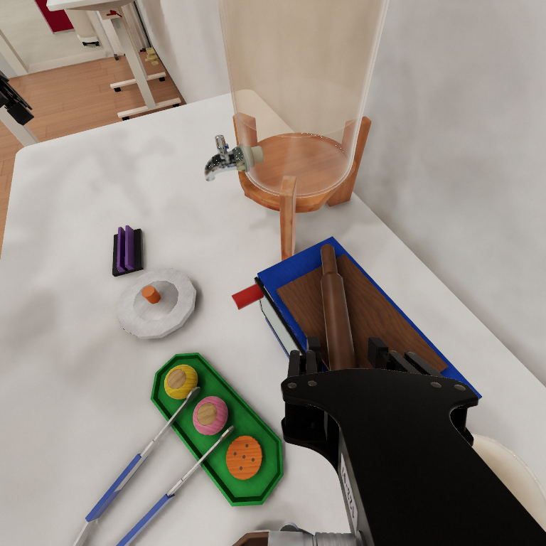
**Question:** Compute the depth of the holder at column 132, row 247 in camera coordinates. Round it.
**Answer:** I'd estimate 42cm.

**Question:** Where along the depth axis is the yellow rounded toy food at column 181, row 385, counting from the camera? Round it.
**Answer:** Roughly 28cm from the viewpoint.

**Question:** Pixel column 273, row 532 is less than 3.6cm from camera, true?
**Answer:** no

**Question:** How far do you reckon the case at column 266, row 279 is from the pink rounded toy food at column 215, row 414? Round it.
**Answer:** I'd say 15cm.

